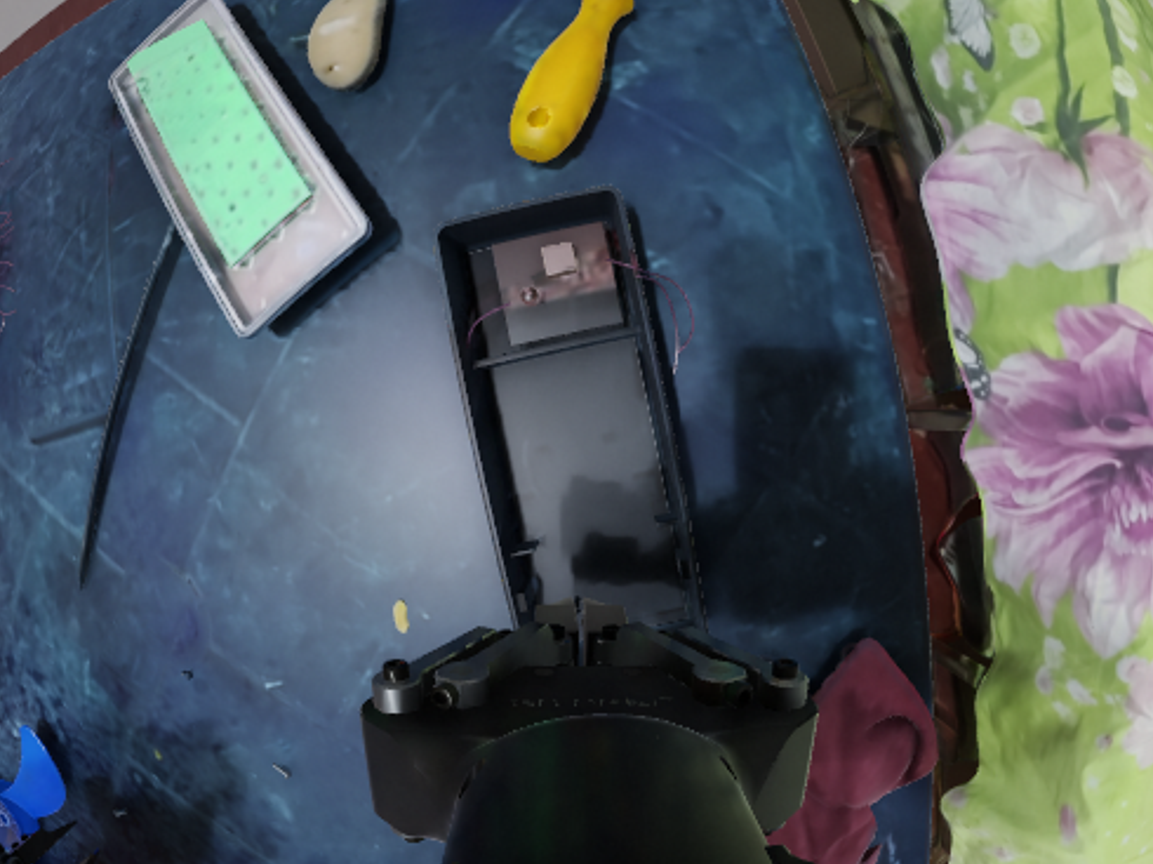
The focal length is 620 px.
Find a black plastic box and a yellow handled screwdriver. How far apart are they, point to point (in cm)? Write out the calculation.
Black plastic box: at (532, 351), depth: about 24.1 cm
Yellow handled screwdriver: at (558, 92), depth: about 21.3 cm
Offset across the image: about 10.6 cm
Depth offset = 24.1 - 21.3 = 2.8 cm
Total distance = sqrt(offset across the image^2 + depth offset^2) = sqrt(10.6^2 + 2.8^2) = 11.0 cm
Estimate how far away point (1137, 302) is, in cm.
42.0
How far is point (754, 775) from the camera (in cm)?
10.1
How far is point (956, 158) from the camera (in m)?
0.56
